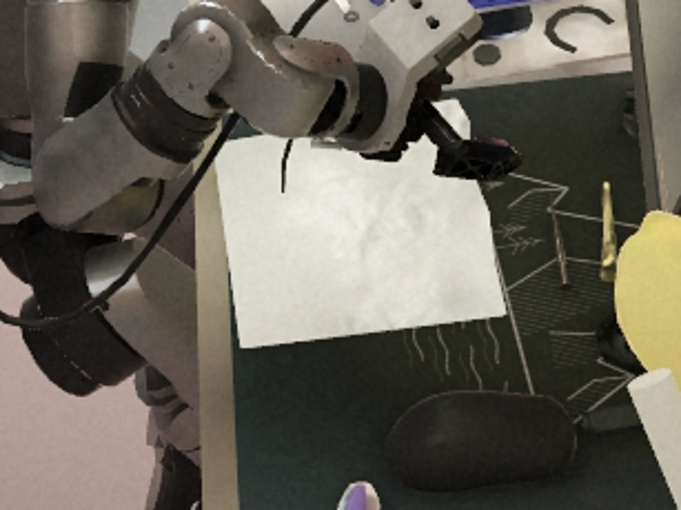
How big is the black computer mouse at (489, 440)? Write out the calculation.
Physical size ≈ 12.0 cm
Edge pixels: (388, 440), (576, 440)
Size in pixels = 576 - 388 = 188 px
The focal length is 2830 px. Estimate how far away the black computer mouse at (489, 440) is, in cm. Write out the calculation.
Distance from the camera = focal length × physical size / size in pixels = 2830 × 12.0 / 188 = 180.6 cm
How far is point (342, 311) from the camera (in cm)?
194.0
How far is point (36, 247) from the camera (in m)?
2.114
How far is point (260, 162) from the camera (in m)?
2.058
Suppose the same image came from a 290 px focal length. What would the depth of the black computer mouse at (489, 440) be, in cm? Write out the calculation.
Distance from the camera = focal length × physical size / size in pixels = 290 × 12.0 / 188 = 18.5 cm
